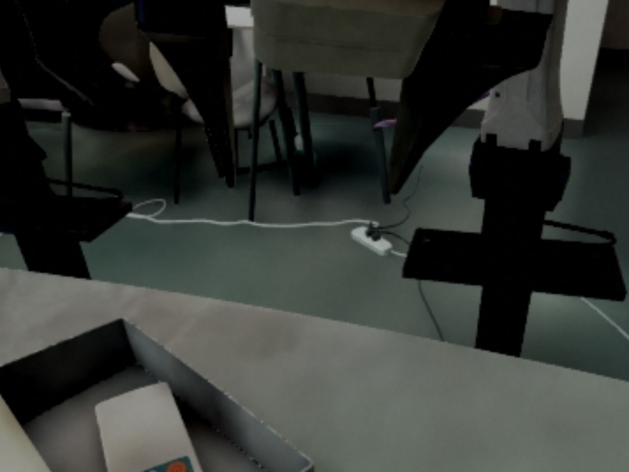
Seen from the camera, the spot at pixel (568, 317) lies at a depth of 1.734 meters.
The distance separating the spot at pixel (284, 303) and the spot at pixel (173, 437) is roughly 1.518 meters.
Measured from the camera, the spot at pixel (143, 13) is 0.173 meters away.
